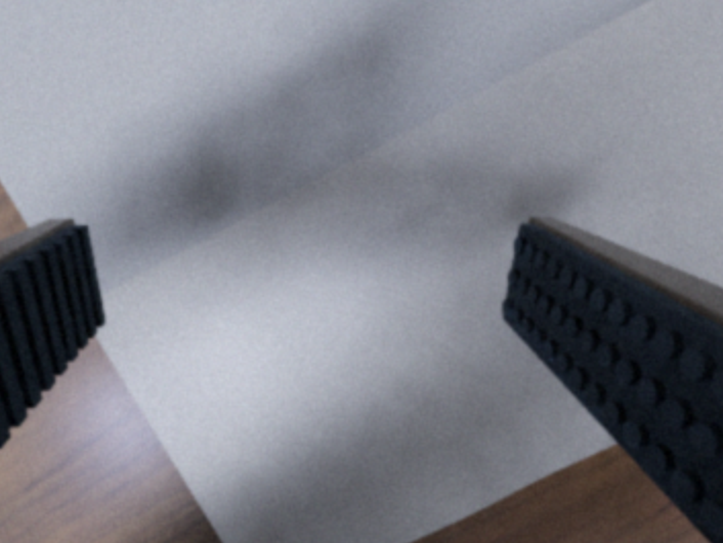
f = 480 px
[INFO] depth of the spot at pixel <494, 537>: 15.8 cm.
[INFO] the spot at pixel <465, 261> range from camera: 14.5 cm.
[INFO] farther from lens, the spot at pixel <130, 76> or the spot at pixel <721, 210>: The spot at pixel <721, 210>.
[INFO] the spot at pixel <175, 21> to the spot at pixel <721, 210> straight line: 16.1 cm.
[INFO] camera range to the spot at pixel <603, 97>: 14.1 cm.
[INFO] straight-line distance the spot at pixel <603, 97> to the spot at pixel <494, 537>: 13.8 cm.
